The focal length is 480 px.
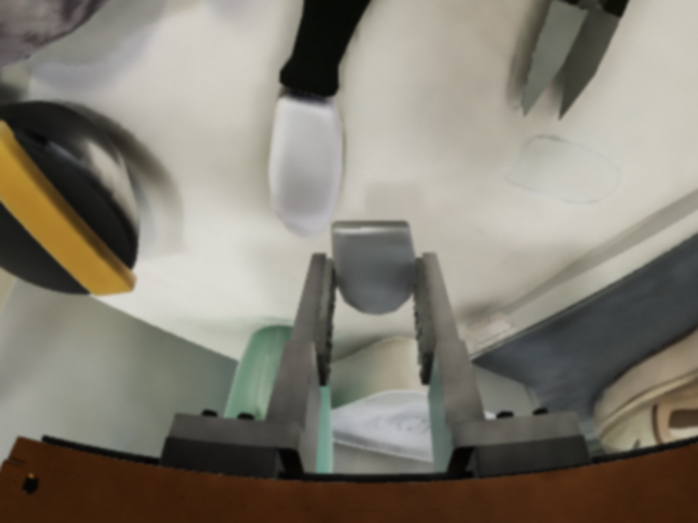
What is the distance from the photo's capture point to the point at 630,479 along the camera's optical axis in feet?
0.239

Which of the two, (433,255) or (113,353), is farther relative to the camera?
(113,353)

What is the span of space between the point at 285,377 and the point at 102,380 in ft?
0.683

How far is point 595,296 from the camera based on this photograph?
0.249 meters

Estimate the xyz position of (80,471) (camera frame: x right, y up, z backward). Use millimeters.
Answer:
(-53, -42, -78)

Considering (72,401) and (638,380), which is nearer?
(72,401)

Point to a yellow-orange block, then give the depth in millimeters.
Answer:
(69, 242), 156 millimeters

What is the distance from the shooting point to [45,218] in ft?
0.478

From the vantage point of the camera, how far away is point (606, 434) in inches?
13.90

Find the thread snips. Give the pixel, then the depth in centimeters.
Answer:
(563,16), 12.0 centimeters

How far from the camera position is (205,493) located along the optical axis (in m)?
0.077

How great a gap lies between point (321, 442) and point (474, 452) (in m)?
0.174

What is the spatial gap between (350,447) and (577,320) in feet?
0.657

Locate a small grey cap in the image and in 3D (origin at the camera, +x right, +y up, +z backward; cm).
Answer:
(374,266), at (0.8, -0.1, -14.5)

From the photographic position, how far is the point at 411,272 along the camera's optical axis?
0.483 ft

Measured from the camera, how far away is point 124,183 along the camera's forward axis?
0.160 metres

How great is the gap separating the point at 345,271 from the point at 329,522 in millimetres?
86

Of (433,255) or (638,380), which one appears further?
(638,380)

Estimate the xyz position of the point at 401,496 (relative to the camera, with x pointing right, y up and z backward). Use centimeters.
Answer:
(0.9, -4.1, -7.6)

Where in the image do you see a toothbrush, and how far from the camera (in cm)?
(643, 229), 19.5 cm

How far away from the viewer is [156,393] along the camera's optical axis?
0.280 meters
